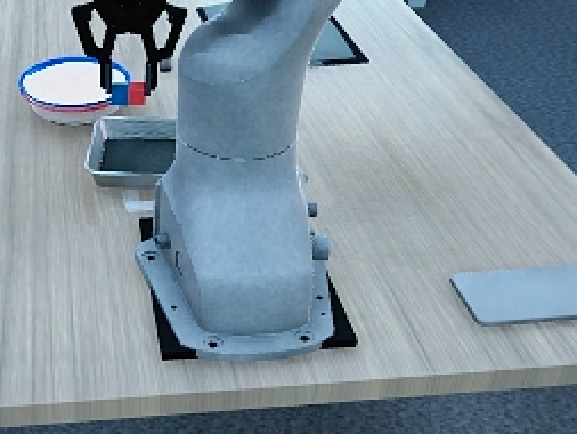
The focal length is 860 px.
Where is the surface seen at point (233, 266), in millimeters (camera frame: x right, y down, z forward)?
(-48, 41, 734)

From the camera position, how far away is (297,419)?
169.0cm

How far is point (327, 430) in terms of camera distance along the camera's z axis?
167.6 centimetres

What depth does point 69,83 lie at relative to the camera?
3.687ft

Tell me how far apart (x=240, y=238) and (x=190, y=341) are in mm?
99

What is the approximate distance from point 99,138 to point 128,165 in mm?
56

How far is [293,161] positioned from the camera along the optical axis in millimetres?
779

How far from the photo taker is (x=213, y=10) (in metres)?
1.40

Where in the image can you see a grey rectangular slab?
(532, 302)

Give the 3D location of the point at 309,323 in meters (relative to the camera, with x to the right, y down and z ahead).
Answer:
(0.015, 0.093, 0.776)

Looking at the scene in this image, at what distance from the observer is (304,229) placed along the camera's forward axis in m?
0.77

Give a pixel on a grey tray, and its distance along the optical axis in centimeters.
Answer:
(160, 124), 103.5 centimeters

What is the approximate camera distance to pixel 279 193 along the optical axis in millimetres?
766

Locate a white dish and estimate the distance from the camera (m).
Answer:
[101, 113], 1.050 m

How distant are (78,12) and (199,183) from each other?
322mm

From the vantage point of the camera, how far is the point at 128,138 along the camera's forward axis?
40.79 inches
